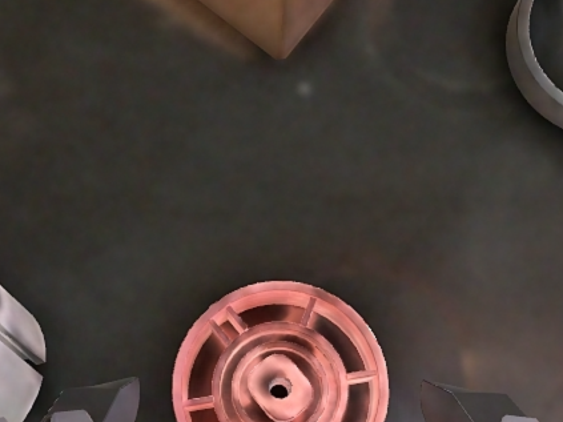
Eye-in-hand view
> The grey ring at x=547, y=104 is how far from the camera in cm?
27.0
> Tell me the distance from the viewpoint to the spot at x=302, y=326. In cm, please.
23.9
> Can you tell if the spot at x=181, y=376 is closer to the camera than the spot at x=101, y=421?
No
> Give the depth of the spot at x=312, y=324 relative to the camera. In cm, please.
25.5
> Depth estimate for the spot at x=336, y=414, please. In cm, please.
23.4
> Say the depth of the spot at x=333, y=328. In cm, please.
25.5
